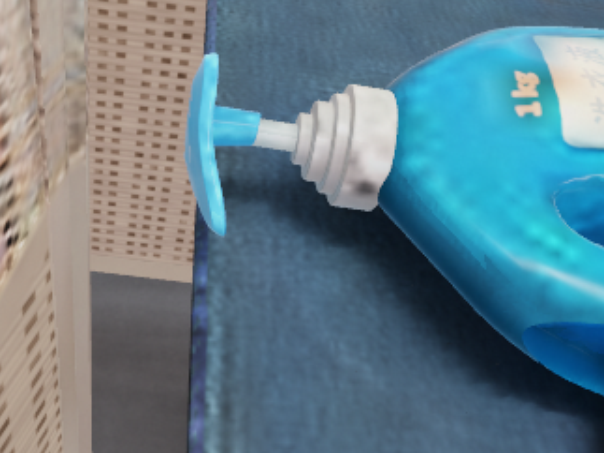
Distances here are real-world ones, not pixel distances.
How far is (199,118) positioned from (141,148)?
0.742 meters

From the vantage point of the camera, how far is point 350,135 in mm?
207

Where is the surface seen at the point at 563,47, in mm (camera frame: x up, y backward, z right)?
(54, -234, 80)

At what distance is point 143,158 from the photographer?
930 millimetres

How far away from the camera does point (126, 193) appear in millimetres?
972

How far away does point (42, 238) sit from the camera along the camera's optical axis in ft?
1.109

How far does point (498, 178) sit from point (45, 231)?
0.715 ft

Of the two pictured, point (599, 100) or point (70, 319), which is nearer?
point (599, 100)

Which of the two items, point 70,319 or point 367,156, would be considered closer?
point 367,156

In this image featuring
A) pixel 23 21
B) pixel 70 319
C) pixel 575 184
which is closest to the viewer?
pixel 575 184

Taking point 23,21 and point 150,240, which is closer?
point 23,21

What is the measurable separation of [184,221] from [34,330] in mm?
645

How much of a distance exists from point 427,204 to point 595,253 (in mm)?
43

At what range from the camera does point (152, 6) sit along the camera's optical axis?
784 mm

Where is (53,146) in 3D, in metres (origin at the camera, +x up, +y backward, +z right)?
(0.033, -0.310, -0.103)

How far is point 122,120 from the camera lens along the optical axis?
0.887 m

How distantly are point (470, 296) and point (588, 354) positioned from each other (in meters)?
0.043

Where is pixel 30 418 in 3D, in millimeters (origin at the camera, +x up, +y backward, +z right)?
(-106, -413, -150)

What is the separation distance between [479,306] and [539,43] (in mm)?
89

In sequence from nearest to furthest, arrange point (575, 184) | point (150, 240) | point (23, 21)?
point (575, 184)
point (23, 21)
point (150, 240)

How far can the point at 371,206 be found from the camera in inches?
8.59

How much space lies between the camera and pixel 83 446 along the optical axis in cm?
53.6

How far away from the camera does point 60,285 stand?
0.380 meters
